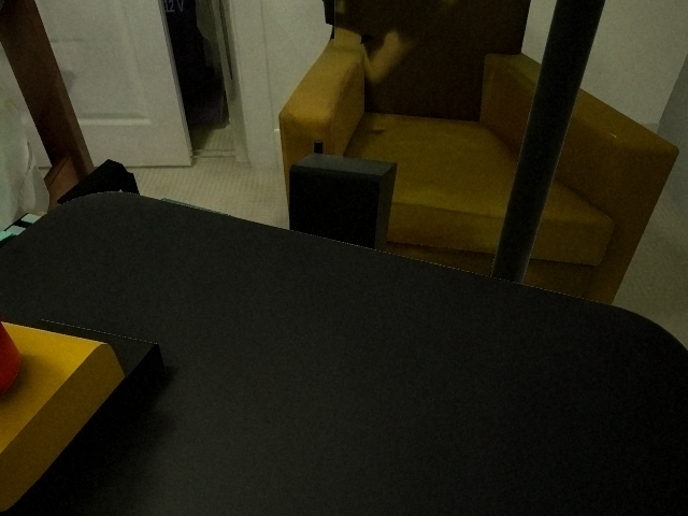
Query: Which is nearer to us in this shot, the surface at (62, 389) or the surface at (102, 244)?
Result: Looks like the surface at (62, 389).
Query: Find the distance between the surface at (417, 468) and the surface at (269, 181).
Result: roughly 196.3 centimeters
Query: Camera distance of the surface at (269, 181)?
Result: Roughly 215.4 centimeters.
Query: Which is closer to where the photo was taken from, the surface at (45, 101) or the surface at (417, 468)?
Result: Pretty sure it's the surface at (417, 468).
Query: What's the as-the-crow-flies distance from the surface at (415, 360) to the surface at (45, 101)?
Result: Straight line: 114.4 centimeters.
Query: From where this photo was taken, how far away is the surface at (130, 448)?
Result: Estimated at 26.5 centimeters.
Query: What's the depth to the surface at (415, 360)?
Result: Depth: 30.2 centimeters.
